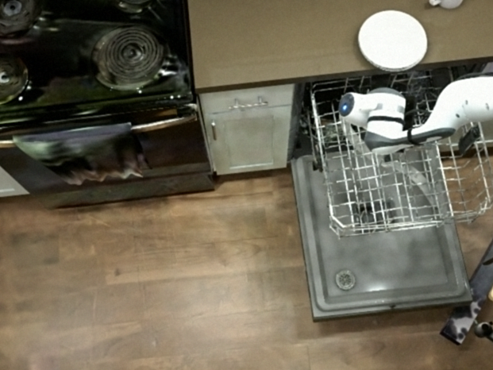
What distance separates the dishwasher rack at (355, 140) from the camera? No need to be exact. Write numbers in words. Two hundred thirty centimetres.
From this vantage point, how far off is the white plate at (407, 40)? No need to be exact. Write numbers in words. One hundred ninety-nine centimetres.
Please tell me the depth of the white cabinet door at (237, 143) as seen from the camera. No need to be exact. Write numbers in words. Two hundred forty-nine centimetres.
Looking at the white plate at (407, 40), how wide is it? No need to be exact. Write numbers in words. Twenty centimetres.
